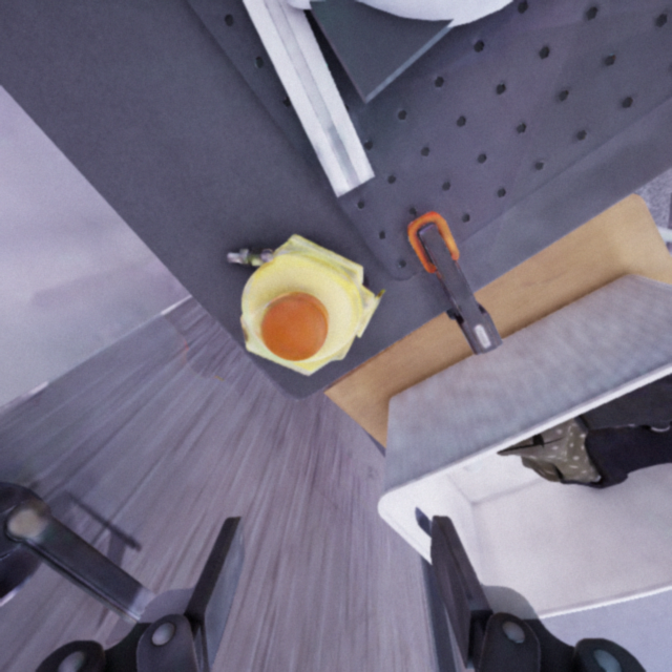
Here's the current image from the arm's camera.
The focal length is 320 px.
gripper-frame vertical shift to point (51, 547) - down: 82 millimetres
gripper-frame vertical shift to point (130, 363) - down: 16 millimetres
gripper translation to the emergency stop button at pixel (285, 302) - left: 29 millimetres; up: 86 millimetres; forward: 60 millimetres
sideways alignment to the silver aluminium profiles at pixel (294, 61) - left: 24 millimetres
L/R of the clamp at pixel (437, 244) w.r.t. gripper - right
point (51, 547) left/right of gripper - left
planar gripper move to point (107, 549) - left: 217 millimetres; down: 157 millimetres
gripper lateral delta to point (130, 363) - left: 268 millimetres
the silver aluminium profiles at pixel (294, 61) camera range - 180 millimetres
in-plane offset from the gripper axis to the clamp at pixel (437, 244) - right: 66 millimetres; up: 120 millimetres
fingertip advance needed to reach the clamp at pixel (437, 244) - 102 millimetres
